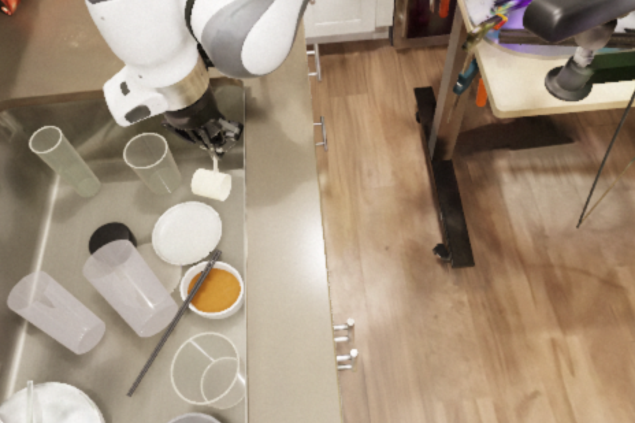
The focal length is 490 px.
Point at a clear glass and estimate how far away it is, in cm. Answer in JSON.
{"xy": [207, 375], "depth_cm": 70.4}
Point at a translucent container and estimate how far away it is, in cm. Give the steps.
Location: (74, 331)
Opposite edges: (18, 283), (98, 343)
Size in pixels = √((98 − 18)² + (343 − 283)²) = 100 px
Actual size ≈ 14.7 cm
Depth = focal length × actual size ÷ size in pixels = 490 × 14.7 ÷ 100 = 72.0 cm
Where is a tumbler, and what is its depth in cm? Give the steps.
Location: (58, 156)
Opposite edges: (37, 131), (99, 190)
Size in pixels = √((99 − 37)² + (190 − 131)²) = 86 px
Actual size ≈ 14.7 cm
Depth = focal length × actual size ÷ size in pixels = 490 × 14.7 ÷ 86 = 83.8 cm
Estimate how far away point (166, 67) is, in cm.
56.5
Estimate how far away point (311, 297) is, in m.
0.569
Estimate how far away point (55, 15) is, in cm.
84.0
